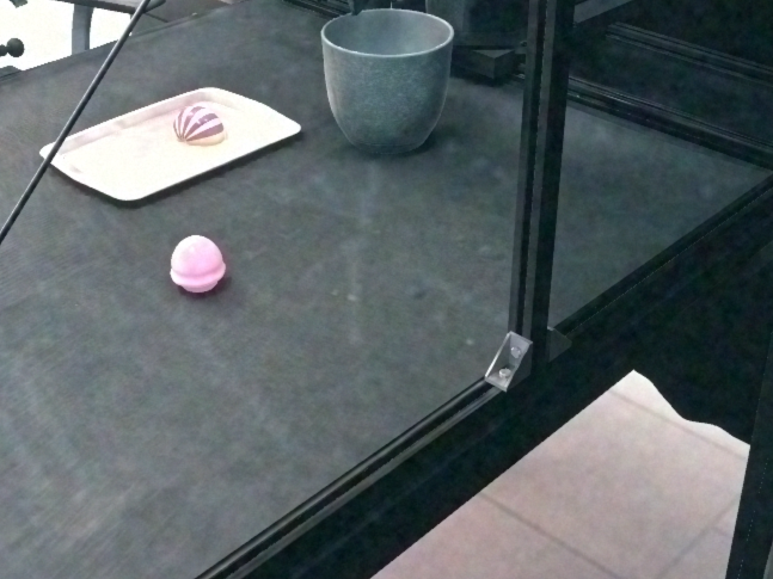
The real-world width of the grey rounded container is close to 11cm.
The distance from the camera to the grey rounded container is 112cm.
Taking depth into account, the grey rounded container located at x=380, y=85 and the pale pink tray located at x=128, y=170 are 25cm apart.
The distance from the camera to the pale pink tray located at x=128, y=170 is 114cm.
